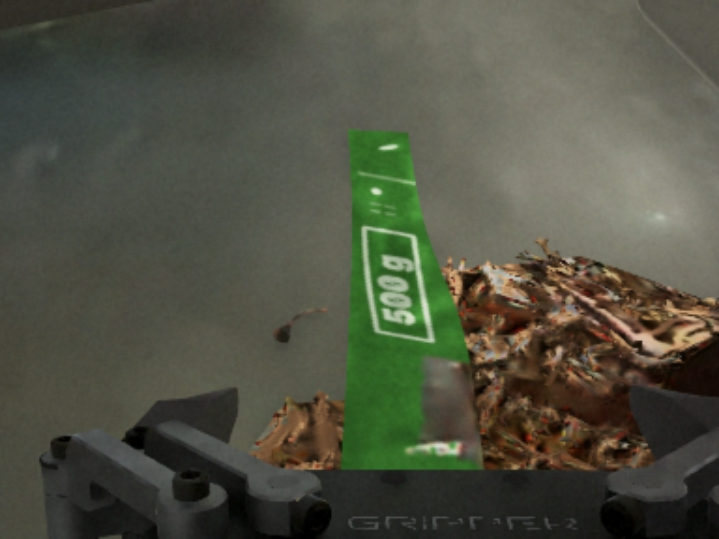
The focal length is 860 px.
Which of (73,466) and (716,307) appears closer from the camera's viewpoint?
(73,466)

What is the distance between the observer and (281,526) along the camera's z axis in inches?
4.72

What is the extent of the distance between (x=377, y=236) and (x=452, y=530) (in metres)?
0.267

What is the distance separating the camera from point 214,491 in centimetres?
12.2

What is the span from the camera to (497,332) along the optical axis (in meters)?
0.347

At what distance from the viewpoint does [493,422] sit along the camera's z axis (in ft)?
1.022

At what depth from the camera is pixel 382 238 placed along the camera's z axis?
38.4 centimetres

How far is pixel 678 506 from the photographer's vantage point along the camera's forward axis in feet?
0.390

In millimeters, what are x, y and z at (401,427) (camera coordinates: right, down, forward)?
(15, 55, 296)

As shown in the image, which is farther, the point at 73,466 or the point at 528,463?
the point at 528,463

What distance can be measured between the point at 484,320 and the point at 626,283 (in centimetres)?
6.5

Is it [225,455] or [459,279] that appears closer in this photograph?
[225,455]

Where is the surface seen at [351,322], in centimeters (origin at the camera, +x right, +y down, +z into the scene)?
(-0.3, 2.1, 33.9)

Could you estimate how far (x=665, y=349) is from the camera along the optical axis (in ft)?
1.078

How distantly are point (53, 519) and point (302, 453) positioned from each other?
0.153 meters

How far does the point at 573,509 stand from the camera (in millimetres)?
129

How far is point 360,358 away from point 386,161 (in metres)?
0.133

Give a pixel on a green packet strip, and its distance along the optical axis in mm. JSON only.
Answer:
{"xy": [420, 380], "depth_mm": 312}
